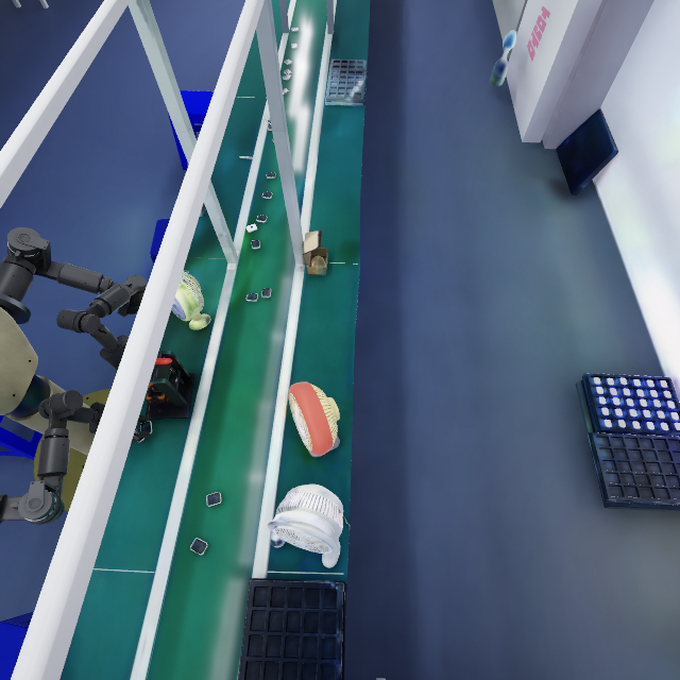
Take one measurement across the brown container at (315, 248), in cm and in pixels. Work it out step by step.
Real size ~ 18.5 cm
Edges: (315, 231), (315, 275)
Apparent size = 275 - 231 = 44 px
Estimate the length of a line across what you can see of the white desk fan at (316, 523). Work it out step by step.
Real size ~ 20.2 cm
Edges: (277, 508), (341, 533)
Apparent size = sqrt((341 - 277)**2 + (533 - 508)**2) = 69 px
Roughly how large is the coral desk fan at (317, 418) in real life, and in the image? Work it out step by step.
Real size ~ 23.3 cm
Edges: (303, 382), (330, 450)
Apparent size = sqrt((330 - 303)**2 + (450 - 382)**2) = 73 px
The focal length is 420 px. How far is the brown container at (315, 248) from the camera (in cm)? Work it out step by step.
Distance from the camera = focal length * real size / apparent size = 420 * 18.5 / 44 = 176.6 cm
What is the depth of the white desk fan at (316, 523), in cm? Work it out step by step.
Distance from the camera = focal length * real size / apparent size = 420 * 20.2 / 69 = 123.0 cm
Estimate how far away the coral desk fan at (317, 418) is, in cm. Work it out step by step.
Distance from the camera = focal length * real size / apparent size = 420 * 23.3 / 73 = 134.1 cm
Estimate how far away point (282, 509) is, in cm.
123.7
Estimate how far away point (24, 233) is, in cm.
128.1
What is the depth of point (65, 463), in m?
1.106
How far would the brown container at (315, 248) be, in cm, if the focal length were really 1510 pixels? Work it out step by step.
Distance from the camera = focal length * real size / apparent size = 1510 * 18.5 / 44 = 634.9 cm
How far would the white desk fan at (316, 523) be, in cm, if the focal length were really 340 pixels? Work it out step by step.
Distance from the camera = focal length * real size / apparent size = 340 * 20.2 / 69 = 99.5 cm
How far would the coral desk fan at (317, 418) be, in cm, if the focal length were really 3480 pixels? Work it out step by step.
Distance from the camera = focal length * real size / apparent size = 3480 * 23.3 / 73 = 1110.7 cm
